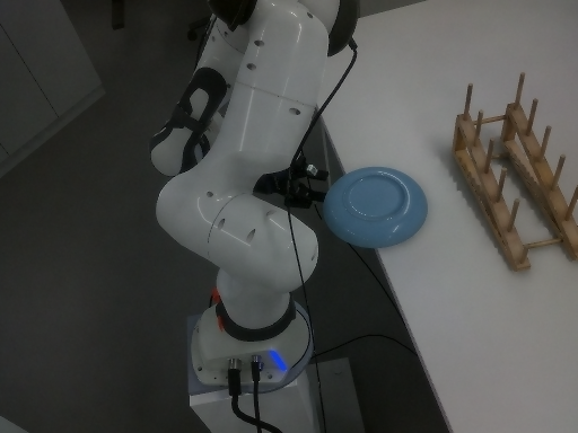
Question: Now determine: the blue plate located at (383, 215) or pixel (34, 362), which is farther from the camera?
Answer: Given the blue plate located at (383, 215) and pixel (34, 362), the farther one from the lens is pixel (34, 362).

Question: Compare the wooden plate rack located at (489, 192) with pixel (167, 210): which one is closer to the camera?
Answer: Measured from the camera, the closer of the wooden plate rack located at (489, 192) and pixel (167, 210) is pixel (167, 210).

Question: Let me know the depth of pixel (55, 90). No need to be exact.
Answer: The z-distance from the camera to pixel (55, 90) is 2.5 m.

Question: What distance is there between the blue plate located at (383, 215) and pixel (224, 223)? No need to be exact.
Answer: A string stretched from the blue plate located at (383, 215) to pixel (224, 223) would measure 0.4 m.

Question: Compared with pixel (224, 223), is pixel (143, 397) closer to the camera?
Answer: no

